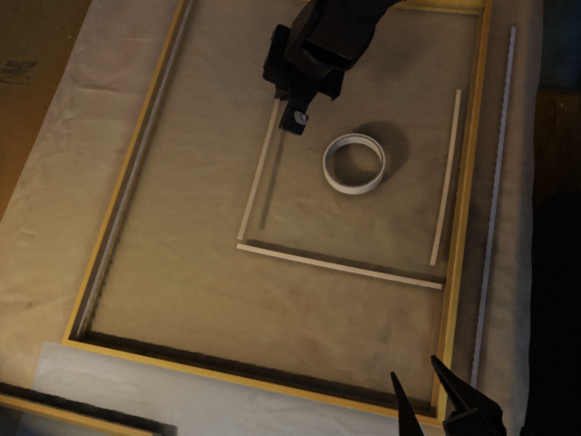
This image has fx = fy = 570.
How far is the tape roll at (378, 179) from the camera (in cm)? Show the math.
Physical size: about 8.3 cm
Edge pixels: (354, 133), (354, 194)
Size in pixels = 194 - 133 = 61 px
Depth = focal length * physical size / size in pixels = 570 * 8.3 / 61 = 77.6 cm
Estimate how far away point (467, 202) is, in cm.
70.3
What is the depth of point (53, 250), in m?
0.785
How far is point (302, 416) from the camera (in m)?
0.665
